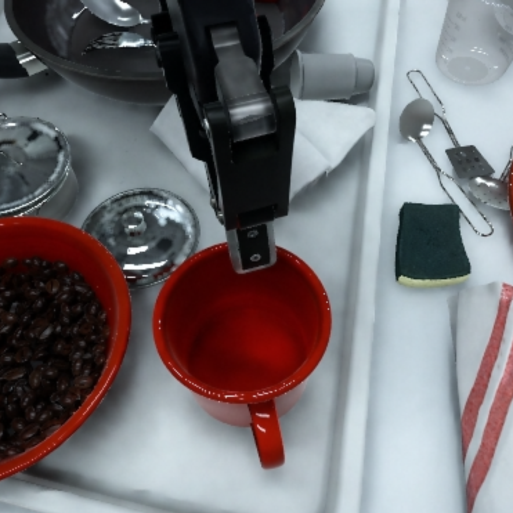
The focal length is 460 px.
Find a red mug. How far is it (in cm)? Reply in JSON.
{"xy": [242, 349], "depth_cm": 30.6}
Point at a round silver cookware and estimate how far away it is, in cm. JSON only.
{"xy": [13, 161], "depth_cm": 34.6}
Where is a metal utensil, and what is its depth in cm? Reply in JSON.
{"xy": [491, 202], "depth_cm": 35.8}
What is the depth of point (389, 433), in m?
0.282
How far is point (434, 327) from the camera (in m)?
0.317
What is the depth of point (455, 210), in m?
0.349
